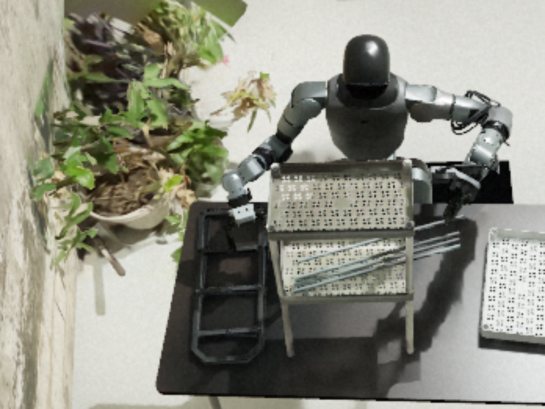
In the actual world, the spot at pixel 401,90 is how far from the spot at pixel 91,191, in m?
1.49 metres

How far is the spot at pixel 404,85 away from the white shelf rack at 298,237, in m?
0.60 metres

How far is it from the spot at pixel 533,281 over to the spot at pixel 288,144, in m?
0.70 metres

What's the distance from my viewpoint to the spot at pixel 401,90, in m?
2.56 metres

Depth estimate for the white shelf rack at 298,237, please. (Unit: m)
2.17 metres

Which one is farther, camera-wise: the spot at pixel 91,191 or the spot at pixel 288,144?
The spot at pixel 91,191

